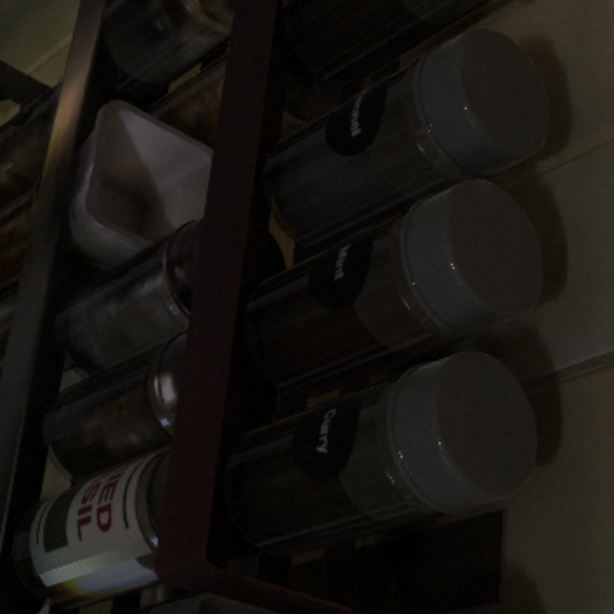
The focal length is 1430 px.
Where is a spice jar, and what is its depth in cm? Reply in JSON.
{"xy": [486, 455], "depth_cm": 39.1}
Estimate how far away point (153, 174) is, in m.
0.595
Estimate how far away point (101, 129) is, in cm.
54.9
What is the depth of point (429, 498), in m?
0.394
